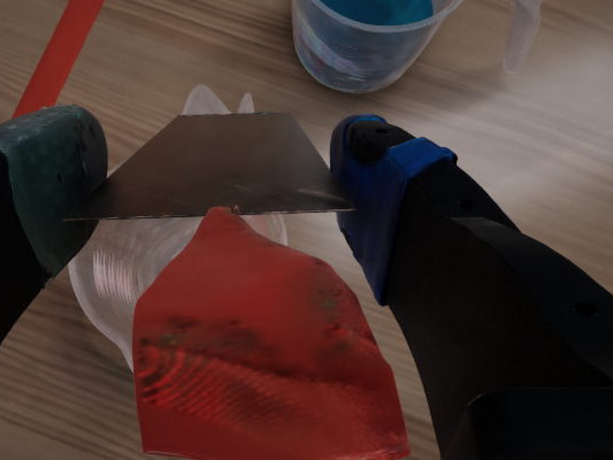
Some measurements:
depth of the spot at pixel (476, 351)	0.077 m
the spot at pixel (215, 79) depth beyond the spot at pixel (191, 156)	0.229 m
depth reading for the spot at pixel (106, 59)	0.369 m
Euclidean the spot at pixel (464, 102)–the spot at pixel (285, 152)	0.256 m
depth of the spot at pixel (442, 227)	0.083 m
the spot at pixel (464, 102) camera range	0.371 m
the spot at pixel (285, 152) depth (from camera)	0.143 m
